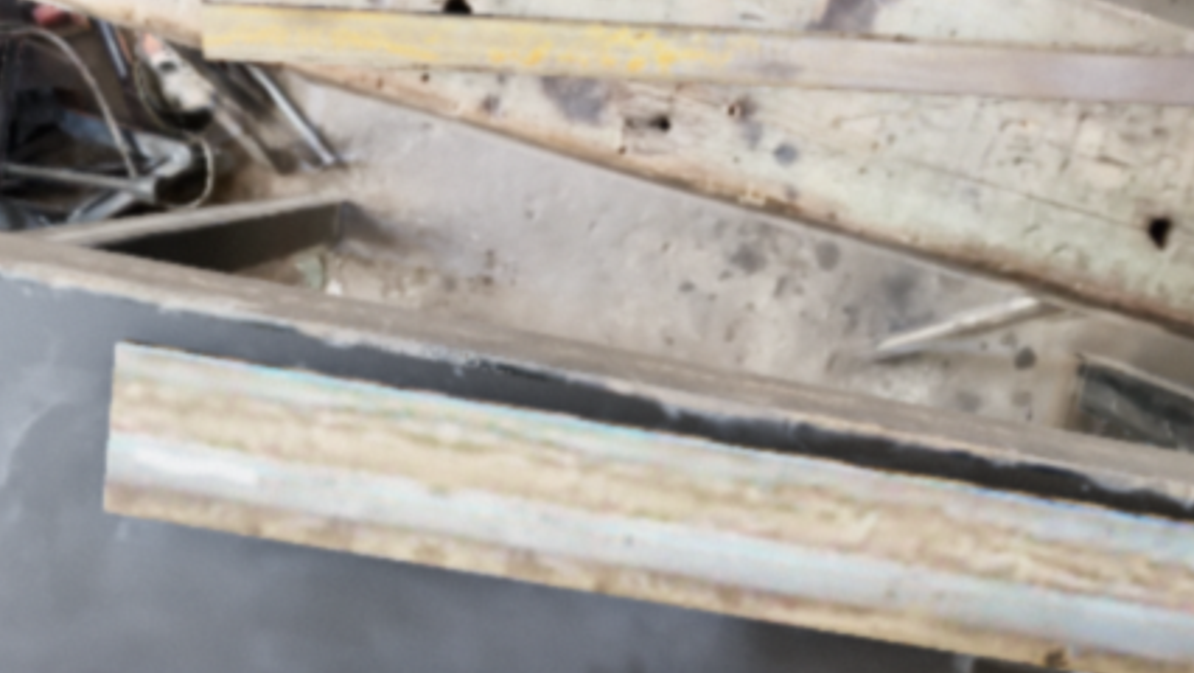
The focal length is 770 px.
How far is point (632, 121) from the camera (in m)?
0.435
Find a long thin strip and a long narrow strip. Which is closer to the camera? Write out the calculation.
Long thin strip: pixel (542, 51), depth ≈ 42.5 cm
Long narrow strip: pixel (845, 553), depth ≈ 13.6 cm
Depths: 13.6 < 42.5
Answer: long narrow strip
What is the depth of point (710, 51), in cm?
42.7
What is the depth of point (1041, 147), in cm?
44.2
